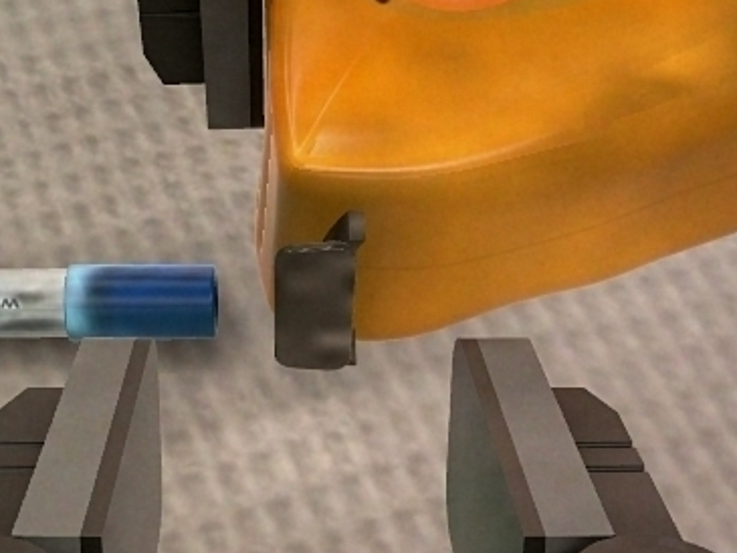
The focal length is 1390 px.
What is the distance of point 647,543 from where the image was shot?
100 millimetres

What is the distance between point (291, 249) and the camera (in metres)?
0.12

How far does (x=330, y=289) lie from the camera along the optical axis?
0.420ft

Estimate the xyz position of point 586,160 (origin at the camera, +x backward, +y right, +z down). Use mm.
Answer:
(-129, 20, -11)

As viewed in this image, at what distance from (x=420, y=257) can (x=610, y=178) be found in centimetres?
1.9

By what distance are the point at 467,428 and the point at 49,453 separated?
3.9 cm

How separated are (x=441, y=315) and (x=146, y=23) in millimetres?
46

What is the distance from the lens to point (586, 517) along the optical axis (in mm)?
104

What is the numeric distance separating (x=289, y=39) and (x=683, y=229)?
47 mm

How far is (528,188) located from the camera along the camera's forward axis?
128 mm

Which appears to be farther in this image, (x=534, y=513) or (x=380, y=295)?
(x=380, y=295)

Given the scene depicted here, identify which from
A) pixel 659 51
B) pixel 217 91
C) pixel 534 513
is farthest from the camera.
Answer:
pixel 217 91

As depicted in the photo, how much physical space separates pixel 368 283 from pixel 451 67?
0.02 m

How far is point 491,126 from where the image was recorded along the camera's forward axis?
126 mm

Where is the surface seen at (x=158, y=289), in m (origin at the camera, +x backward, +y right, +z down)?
(-0.297, -0.045, 0.003)

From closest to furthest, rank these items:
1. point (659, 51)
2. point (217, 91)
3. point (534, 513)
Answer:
1. point (534, 513)
2. point (659, 51)
3. point (217, 91)

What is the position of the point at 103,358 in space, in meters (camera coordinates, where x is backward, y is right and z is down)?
(-0.127, -0.024, 0.008)

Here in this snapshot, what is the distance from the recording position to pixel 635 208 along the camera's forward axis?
139mm

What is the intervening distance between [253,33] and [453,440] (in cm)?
4.9

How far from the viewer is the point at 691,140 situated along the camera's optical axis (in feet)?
0.44

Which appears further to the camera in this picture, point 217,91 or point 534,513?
point 217,91

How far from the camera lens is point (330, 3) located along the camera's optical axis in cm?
13.1
